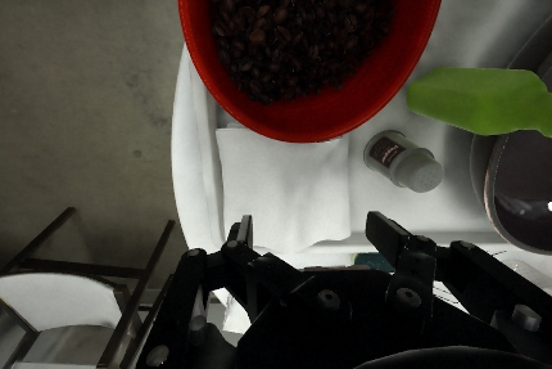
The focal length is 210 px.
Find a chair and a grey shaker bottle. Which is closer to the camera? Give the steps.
Chair: pixel (63, 306), depth ≈ 88.9 cm
Grey shaker bottle: pixel (399, 156), depth ≈ 18.6 cm
Depths: 18.6 < 88.9
Closer to the camera: grey shaker bottle
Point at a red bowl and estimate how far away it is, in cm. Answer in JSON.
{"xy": [354, 99], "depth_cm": 17.3}
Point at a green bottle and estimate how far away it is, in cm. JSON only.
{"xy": [464, 102], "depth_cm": 14.9}
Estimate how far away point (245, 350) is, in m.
0.062
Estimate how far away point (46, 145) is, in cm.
94.5
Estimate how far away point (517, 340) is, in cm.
6.7
